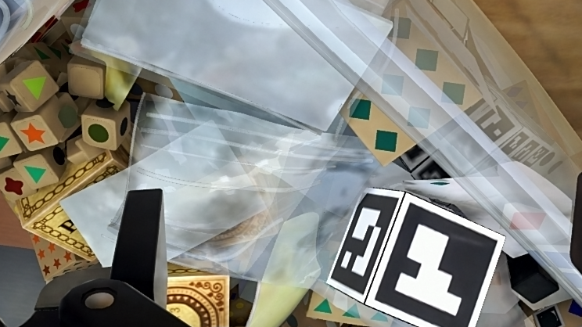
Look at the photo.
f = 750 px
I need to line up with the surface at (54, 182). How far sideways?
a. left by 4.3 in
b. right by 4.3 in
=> a.
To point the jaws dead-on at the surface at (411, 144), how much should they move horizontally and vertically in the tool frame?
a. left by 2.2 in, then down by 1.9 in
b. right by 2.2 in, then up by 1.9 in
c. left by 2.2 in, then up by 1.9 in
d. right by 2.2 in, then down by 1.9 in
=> d.
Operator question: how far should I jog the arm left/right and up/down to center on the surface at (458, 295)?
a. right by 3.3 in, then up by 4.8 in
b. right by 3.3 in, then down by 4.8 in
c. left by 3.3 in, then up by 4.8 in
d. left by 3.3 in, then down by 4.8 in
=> b.
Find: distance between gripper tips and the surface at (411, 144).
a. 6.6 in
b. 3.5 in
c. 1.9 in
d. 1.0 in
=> a.
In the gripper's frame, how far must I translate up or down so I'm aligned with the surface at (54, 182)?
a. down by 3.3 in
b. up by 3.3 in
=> a.
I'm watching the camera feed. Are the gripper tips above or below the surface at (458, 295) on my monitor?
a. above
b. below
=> a.
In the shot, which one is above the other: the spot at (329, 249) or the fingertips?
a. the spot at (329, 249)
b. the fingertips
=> b.
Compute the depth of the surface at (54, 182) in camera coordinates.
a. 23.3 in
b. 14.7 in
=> b.
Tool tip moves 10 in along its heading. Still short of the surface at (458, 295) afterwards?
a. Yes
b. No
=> b.
